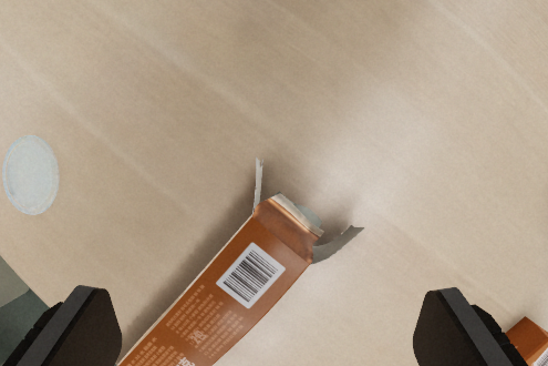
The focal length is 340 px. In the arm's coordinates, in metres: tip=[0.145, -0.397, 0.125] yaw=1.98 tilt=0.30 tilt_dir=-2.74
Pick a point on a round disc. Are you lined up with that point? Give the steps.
Round disc: pixel (28, 187)
Going straight down, the gripper lands at: (270, 224)
Gap right in the picture ~ -0.227 m
Gap up in the picture ~ 0.012 m
Picture right, in the arm's axes = (cos(yaw), sin(yaw)) = (cos(1.98), sin(1.98)) = (-0.398, 0.917)
Picture up, in the arm's axes = (-sin(yaw), cos(yaw)) = (-0.917, -0.398)
Move = gap right * picture right + gap up * picture up = -0.227 * (-0.398, 0.917) + 0.012 * (-0.917, -0.398) = (0.079, -0.213) m
New position = tip + move = (0.145, -0.397) + (0.079, -0.213) = (0.224, -0.610) m
Distance to move = sqrt(0.079**2 + (-0.213)**2) = 0.227 m
Lined up (within 0.02 m)? 0.227 >= 0.02, so no
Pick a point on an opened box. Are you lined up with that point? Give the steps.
Opened box: pixel (231, 304)
Going straight down, the gripper lands at: (270, 224)
Gap right in the picture ~ -0.025 m
Gap up in the picture ~ -0.055 m
Picture right, in the arm's axes = (cos(yaw), sin(yaw)) = (cos(1.98), sin(1.98)) = (-0.398, 0.917)
Picture up, in the arm's axes = (-sin(yaw), cos(yaw)) = (-0.917, -0.398)
Move = gap right * picture right + gap up * picture up = -0.025 * (-0.398, 0.917) + (-0.055) * (-0.917, -0.398) = (0.060, -0.001) m
New position = tip + move = (0.145, -0.397) + (0.060, -0.001) = (0.205, -0.398) m
Distance to move = sqrt(0.060**2 + (-0.001)**2) = 0.060 m
Lined up (within 0.02 m)? 0.060 >= 0.02, so no
